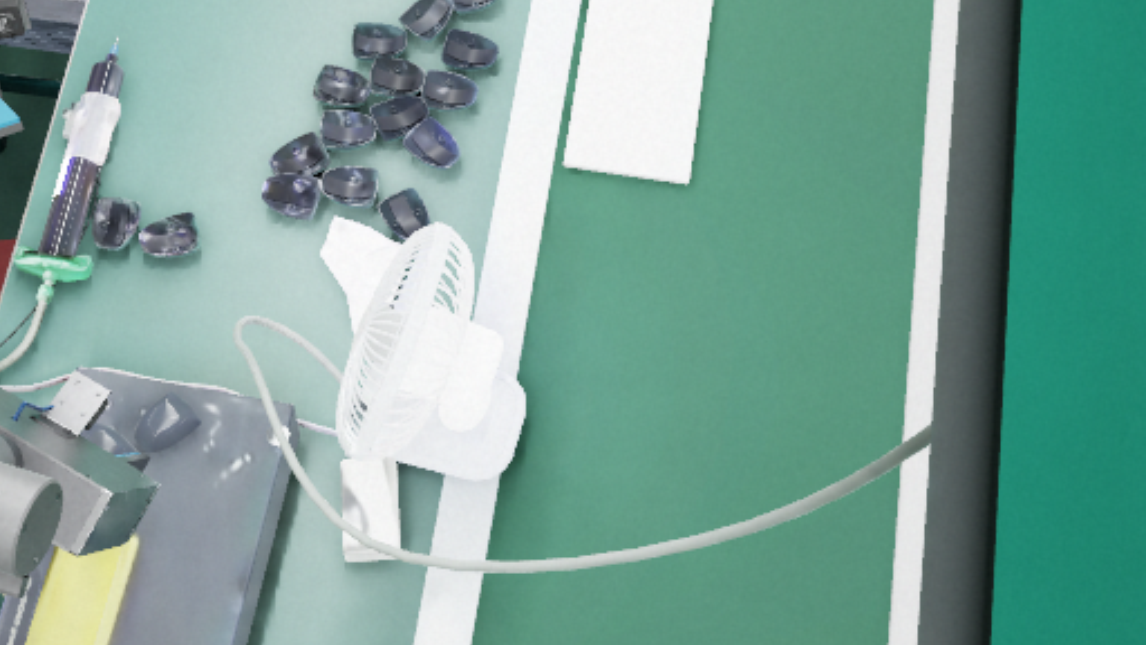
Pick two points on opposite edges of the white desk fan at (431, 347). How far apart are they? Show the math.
Actual span ≈ 10.3 cm
Opposite edges: (354, 334), (501, 359)
Apparent span = √((501 − 354)² + (359 − 334)²) = 149 px
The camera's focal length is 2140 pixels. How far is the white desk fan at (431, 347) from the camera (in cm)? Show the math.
Depth = focal length × actual span ÷ apparent span = 2140 × 10.3 ÷ 149 = 147.9 cm
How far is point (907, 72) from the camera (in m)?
1.795
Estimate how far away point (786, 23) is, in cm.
180.6
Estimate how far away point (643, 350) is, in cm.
165.6
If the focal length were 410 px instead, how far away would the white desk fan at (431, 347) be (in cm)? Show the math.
Depth = focal length × actual span ÷ apparent span = 410 × 10.3 ÷ 149 = 28.3 cm
